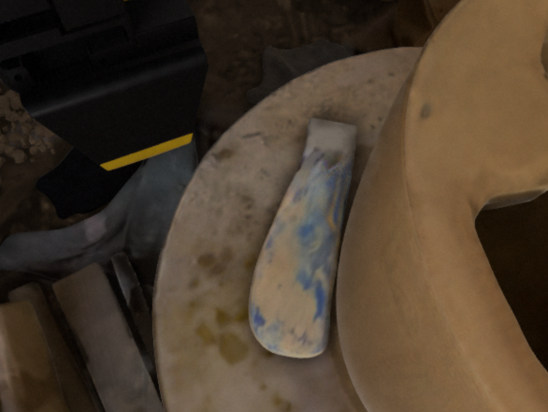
Input: which one closer to camera, pixel (5, 2) or pixel (352, 385)? Reply in plain English.
Output: Going with pixel (5, 2).
Input: Check whether the distance from the camera to pixel (397, 162) exceeds 9.2cm.
Output: yes
Input: Compute the depth of pixel (146, 321) in camera coordinates. Reply in plain English.
Output: The camera is 55.0cm from pixel (146, 321).
